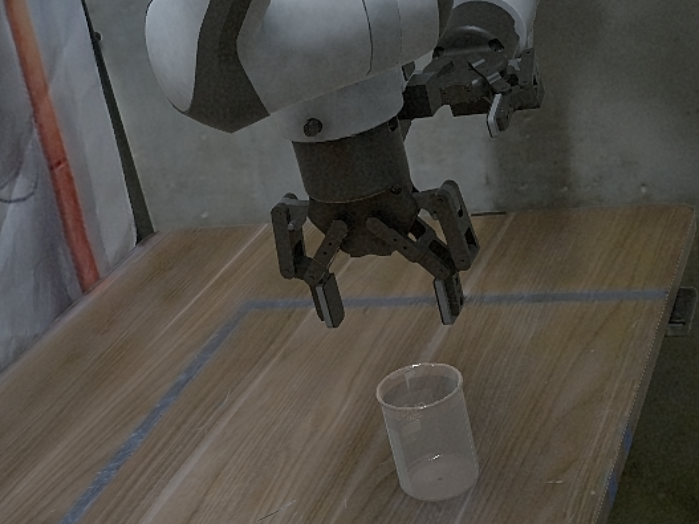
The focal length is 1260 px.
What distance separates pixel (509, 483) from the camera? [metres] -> Pixel (509, 483) is at a depth of 1.056 m.
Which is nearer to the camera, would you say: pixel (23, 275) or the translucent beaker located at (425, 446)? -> Pixel (23, 275) and the translucent beaker located at (425, 446) differ in depth, and the closer of them is the translucent beaker located at (425, 446).
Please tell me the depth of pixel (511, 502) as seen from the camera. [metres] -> In camera coordinates, pixel (511, 502) has a depth of 1.033 m.
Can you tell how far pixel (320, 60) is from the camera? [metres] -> The z-distance from the camera to pixel (320, 60) is 0.706 m.
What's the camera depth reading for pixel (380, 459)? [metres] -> Measured from the camera, pixel (380, 459) is 1.129 m away.
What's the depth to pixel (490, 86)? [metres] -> The z-distance from the camera to pixel (490, 86) is 1.134 m.
